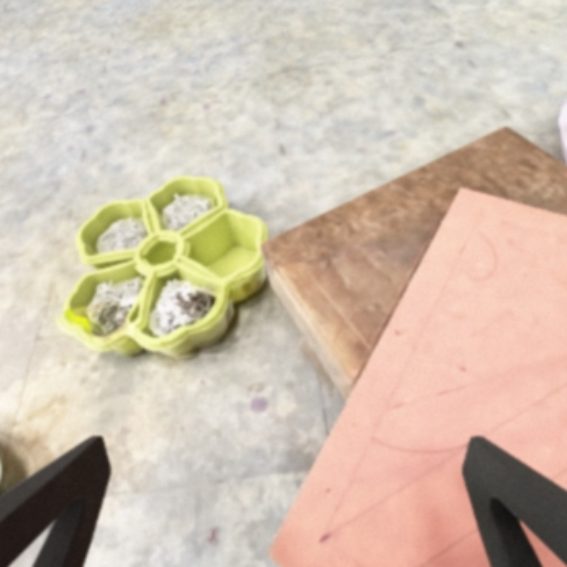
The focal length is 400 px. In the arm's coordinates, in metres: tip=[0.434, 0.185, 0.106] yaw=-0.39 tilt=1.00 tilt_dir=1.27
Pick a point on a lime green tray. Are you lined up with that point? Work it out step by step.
Lime green tray: at (222, 240)
Spot straight below the gripper: (315, 493)
Gap right in the picture ≈ -0.106 m
Gap up in the picture ≈ 0.279 m
Picture right, in the arm's axes = (cos(yaw), sin(yaw)) = (cos(-0.39), sin(-0.39)) = (0.925, -0.380)
Picture up, in the arm's axes = (-sin(yaw), cos(yaw)) = (0.380, 0.925)
Move = gap right × picture right + gap up × picture up = -0.106 × (0.925, -0.380) + 0.279 × (0.380, 0.925) = (0.008, 0.298) m
Target = tip + move = (0.434, 0.185) + (0.008, 0.298) = (0.442, 0.483) m
Length of the move = √(0.008² + 0.298²) = 0.298 m
Lined up (within 0.02 m)? 0.298 ≥ 0.02, so no
